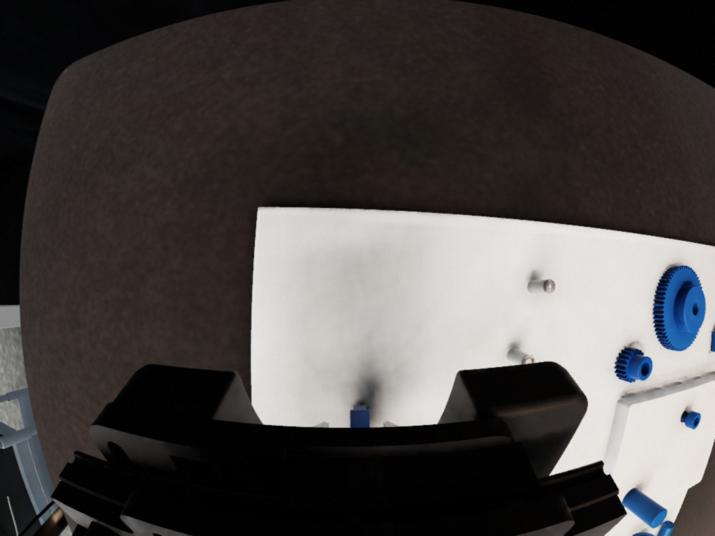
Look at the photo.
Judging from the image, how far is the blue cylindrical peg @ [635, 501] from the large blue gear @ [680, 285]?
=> A string stretched from the blue cylindrical peg @ [635, 501] to the large blue gear @ [680, 285] would measure 15.7 centimetres.
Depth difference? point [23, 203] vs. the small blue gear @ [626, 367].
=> With the small blue gear @ [626, 367] set to zero depth, point [23, 203] sits at 79.0 centimetres.
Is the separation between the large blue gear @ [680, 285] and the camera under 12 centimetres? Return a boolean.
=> False
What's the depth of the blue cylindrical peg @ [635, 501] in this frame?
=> The distance from the camera to the blue cylindrical peg @ [635, 501] is 13.5 centimetres.
